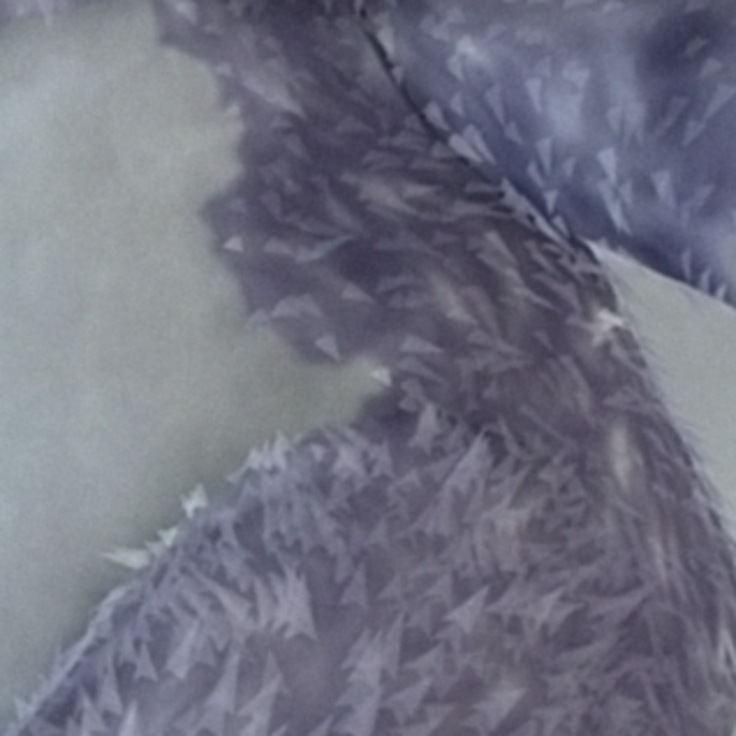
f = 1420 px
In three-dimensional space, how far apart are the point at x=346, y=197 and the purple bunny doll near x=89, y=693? ~70 millimeters.
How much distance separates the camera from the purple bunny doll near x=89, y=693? ~104 millimeters.
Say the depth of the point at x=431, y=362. ~149 millimeters.
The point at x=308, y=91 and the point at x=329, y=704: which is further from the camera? The point at x=308, y=91.
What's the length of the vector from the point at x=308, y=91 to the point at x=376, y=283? ~27 millimeters.
